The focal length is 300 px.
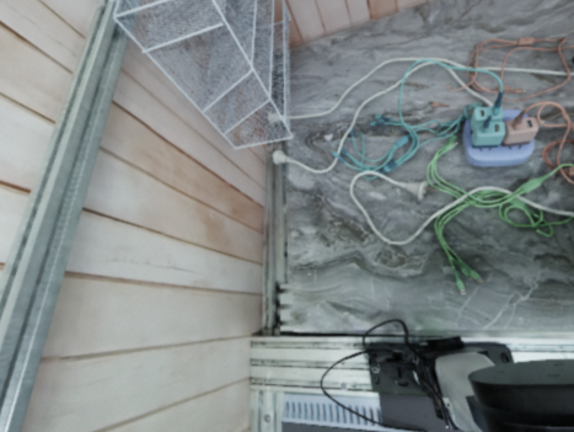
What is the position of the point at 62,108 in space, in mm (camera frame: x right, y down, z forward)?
(-221, -107, 285)

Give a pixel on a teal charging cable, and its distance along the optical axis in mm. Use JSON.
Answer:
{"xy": [377, 122], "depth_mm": 625}

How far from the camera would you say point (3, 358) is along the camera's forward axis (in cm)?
21.5

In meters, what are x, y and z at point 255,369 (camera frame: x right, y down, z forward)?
(-0.060, 0.280, 0.592)

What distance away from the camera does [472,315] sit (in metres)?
0.488

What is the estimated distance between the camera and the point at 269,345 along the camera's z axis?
60.3cm

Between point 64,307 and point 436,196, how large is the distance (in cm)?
56.4

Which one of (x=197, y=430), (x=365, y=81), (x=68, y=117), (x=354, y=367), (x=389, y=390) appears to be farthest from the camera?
(x=365, y=81)

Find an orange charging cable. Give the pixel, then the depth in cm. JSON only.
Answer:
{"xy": [529, 41], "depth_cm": 55.5}

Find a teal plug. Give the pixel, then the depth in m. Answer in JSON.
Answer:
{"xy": [493, 134], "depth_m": 0.473}

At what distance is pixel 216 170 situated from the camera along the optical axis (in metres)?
0.564

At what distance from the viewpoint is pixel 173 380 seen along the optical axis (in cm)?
41.6

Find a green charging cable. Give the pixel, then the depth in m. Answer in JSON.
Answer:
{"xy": [462, 266], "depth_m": 0.505}

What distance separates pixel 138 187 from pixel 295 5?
62.5 cm

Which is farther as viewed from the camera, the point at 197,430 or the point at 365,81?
the point at 365,81

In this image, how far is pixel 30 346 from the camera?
0.756ft

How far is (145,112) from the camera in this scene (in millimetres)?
410

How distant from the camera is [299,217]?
64.3 cm

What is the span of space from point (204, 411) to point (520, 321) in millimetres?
481

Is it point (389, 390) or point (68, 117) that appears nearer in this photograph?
point (68, 117)

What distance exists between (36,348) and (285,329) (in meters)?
0.434
